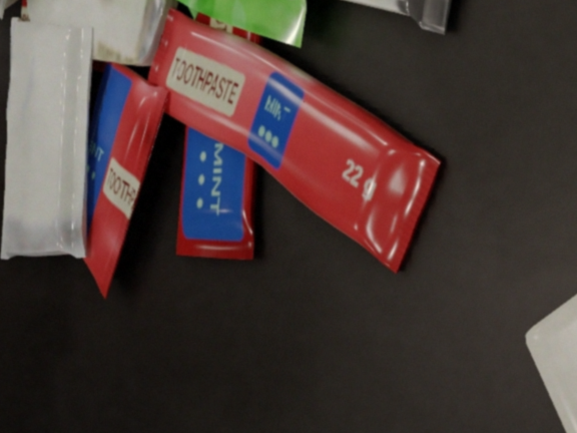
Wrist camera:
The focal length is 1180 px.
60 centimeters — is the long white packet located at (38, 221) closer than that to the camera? Yes
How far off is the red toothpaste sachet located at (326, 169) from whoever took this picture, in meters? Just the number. 0.385
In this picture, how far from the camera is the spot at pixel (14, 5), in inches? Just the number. 22.9
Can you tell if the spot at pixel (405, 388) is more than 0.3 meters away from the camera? Yes
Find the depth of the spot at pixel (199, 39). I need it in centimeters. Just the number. 43.7
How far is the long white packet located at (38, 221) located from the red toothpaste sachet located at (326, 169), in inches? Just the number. 6.8
